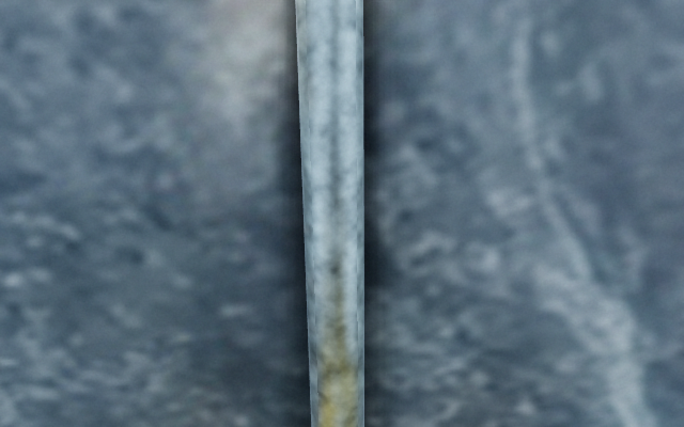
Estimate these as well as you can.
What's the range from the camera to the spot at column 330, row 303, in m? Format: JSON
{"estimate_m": 0.070}

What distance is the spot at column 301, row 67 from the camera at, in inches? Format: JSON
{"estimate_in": 2.5}

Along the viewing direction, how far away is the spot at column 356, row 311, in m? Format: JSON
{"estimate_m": 0.072}

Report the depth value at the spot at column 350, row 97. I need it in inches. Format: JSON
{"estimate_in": 2.5}

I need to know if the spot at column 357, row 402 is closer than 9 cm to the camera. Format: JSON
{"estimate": true}

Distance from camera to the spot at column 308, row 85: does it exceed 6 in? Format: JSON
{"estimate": false}

